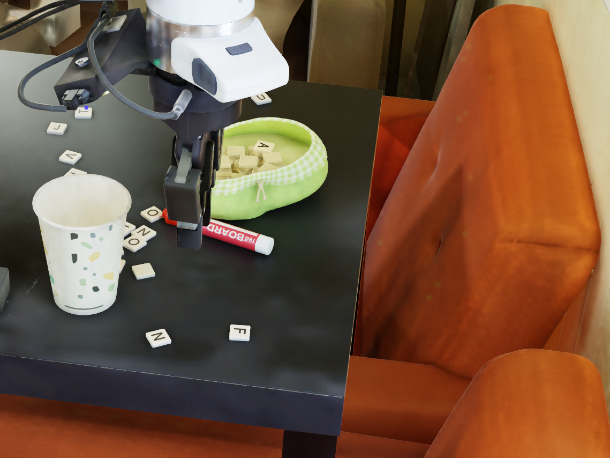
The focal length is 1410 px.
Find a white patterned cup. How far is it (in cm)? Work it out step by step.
Pixel: (92, 220)
Endpoints: (64, 310), (86, 173)
Size in pixels = sqrt((86 - 64)^2 + (310 - 173)^2) = 139 px
Real size: about 12.9 cm
Distance = focal length * real size / size in pixels = 1410 * 12.9 / 139 = 130.9 cm
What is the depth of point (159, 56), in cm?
112.5
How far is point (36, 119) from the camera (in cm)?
159.9
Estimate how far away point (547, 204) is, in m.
1.575
